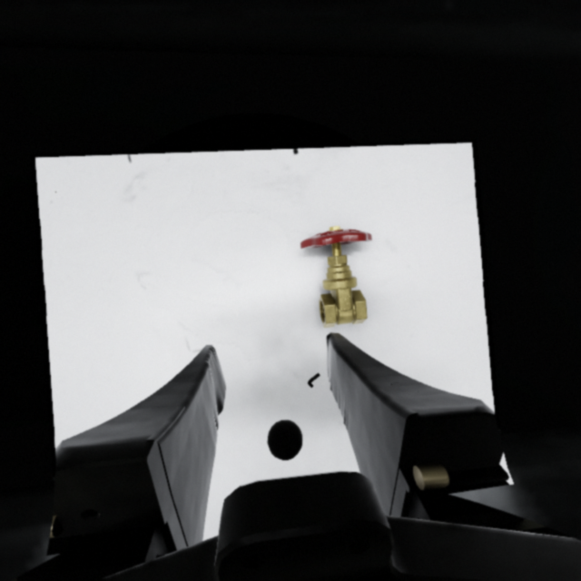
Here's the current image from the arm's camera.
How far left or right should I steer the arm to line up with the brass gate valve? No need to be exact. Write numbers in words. Five centimetres to the right.
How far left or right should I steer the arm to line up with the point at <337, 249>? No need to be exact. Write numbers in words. Five centimetres to the right.
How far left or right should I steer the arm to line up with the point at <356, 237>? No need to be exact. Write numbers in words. Six centimetres to the right.
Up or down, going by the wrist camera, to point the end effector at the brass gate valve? Up.
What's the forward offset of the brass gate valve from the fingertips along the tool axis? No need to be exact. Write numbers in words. Six centimetres.
